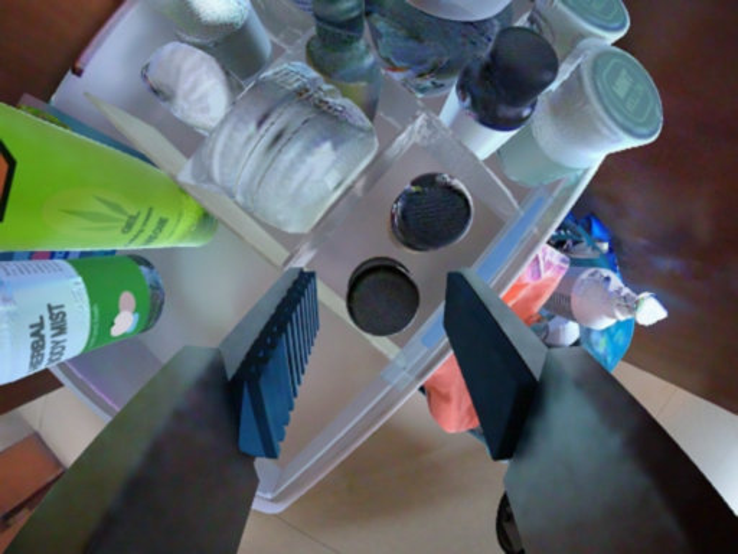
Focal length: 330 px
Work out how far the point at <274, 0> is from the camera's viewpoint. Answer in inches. 4 in
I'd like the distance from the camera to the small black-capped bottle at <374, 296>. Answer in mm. 89 mm
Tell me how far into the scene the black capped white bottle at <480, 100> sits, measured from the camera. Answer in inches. 3 in
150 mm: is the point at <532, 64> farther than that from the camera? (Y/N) N
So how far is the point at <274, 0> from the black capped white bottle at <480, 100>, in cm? 9 cm
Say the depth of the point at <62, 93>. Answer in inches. 3 in
